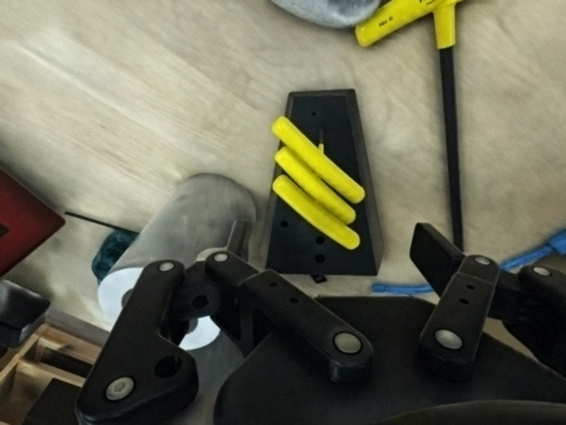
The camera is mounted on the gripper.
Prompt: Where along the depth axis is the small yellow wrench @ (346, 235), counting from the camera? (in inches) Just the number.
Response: 8.5

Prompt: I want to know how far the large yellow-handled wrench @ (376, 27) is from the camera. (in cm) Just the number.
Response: 23.3

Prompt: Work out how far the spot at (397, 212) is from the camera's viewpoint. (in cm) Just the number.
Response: 34.1

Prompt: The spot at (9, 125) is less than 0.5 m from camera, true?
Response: Yes

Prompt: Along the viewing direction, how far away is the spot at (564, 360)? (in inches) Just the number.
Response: 3.7

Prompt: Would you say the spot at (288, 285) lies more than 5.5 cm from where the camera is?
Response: Yes

